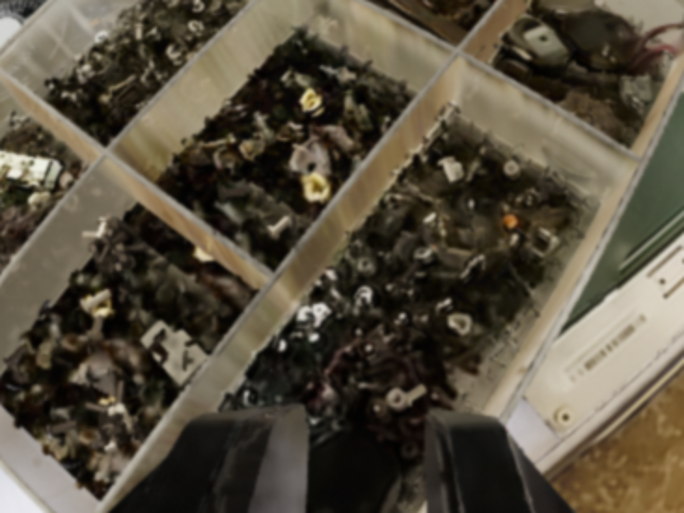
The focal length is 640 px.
Out of the spot at pixel 496,75 and the spot at pixel 602,25, closest to the camera is the spot at pixel 496,75.
Out of the spot at pixel 271,446 and the spot at pixel 278,387, closest to the camera is the spot at pixel 271,446.
Out of the spot at pixel 269,118 and the spot at pixel 621,207, closest to the camera is the spot at pixel 621,207.
The spot at pixel 371,138 sits 15 cm from the camera.
A string stretched from the spot at pixel 496,75 to the spot at pixel 621,207 would measure 4 cm.
